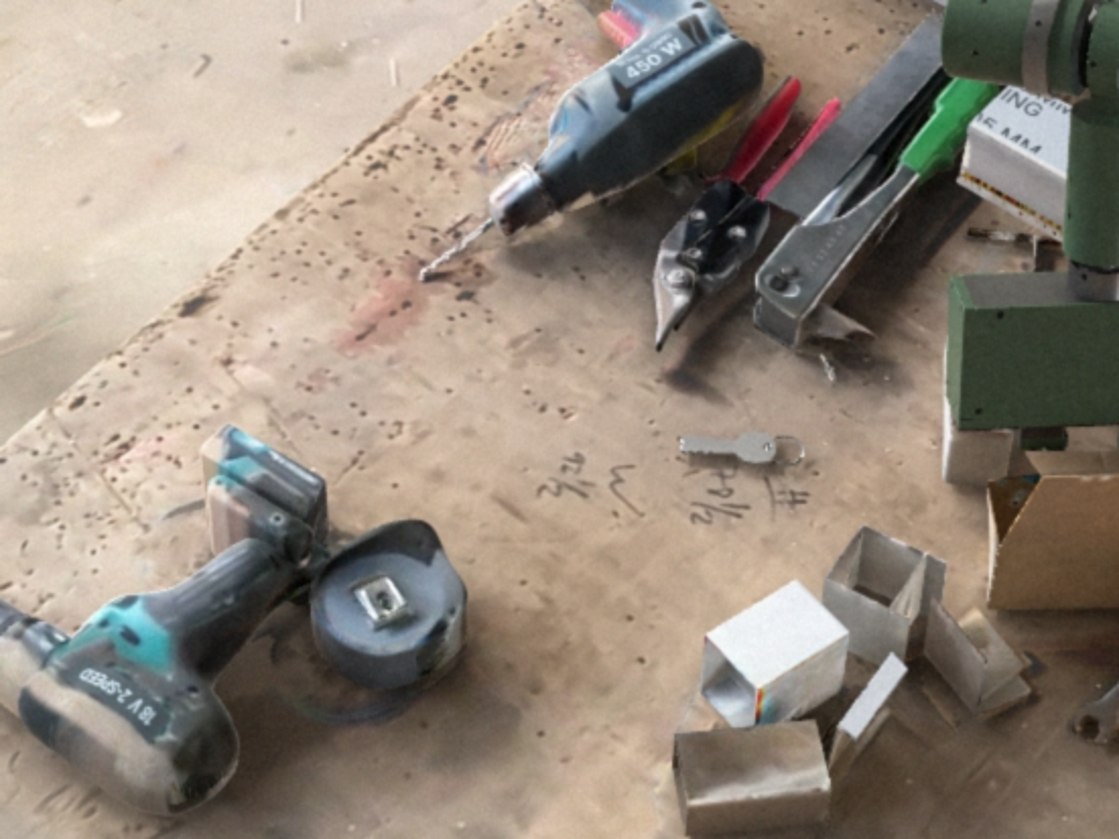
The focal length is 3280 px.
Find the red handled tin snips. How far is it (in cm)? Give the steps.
Position in the image: (721, 248)
Endpoints: (698, 195), (763, 235)
Apparent size = √((763 - 698)² + (235 - 195)²) = 76 px
True size ≈ 4.6 cm
Depth = focal length × true size / apparent size = 3280 × 4.6 / 76 = 198.5 cm
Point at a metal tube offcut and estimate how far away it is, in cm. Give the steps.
Position in the image: (715, 777)
Endpoints: (676, 785), (826, 769)
Apparent size = √((826 - 676)² + (785 - 769)²) = 151 px
True size ≈ 8.1 cm
Depth = focal length × true size / apparent size = 3280 × 8.1 / 151 = 175.9 cm
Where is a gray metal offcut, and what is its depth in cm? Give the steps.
Position in the image: (963, 649)
Endpoints: (930, 604), (1008, 702)
Apparent size = √((1008 - 930)² + (702 - 604)²) = 125 px
True size ≈ 6.8 cm
Depth = focal length × true size / apparent size = 3280 × 6.8 / 125 = 178.4 cm
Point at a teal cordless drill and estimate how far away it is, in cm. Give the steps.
Position in the image: (173, 750)
Endpoints: (71, 764), (259, 441)
Apparent size = √((259 - 71)² + (764 - 441)²) = 374 px
True size ≈ 20.5 cm
Depth = focal length × true size / apparent size = 3280 × 20.5 / 374 = 179.8 cm
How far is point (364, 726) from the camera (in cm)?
172.2
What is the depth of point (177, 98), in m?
3.260
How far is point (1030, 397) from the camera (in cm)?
172.1
